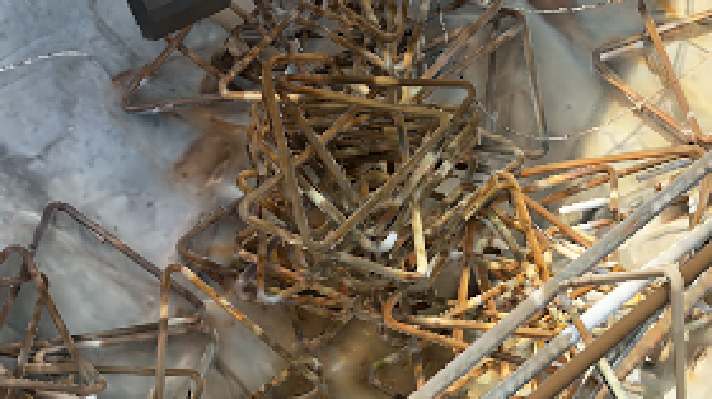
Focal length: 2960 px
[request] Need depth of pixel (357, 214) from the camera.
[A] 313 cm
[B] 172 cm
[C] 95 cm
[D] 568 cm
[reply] B
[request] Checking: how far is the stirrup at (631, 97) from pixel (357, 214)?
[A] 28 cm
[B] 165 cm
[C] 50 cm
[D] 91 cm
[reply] A
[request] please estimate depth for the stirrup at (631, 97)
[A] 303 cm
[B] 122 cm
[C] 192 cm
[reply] C
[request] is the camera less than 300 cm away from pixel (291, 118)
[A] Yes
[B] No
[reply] A
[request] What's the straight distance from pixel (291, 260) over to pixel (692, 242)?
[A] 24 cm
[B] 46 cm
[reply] A
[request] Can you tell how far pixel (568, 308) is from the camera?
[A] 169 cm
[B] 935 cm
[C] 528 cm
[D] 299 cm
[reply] A
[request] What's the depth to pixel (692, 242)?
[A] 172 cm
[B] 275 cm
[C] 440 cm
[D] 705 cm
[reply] A
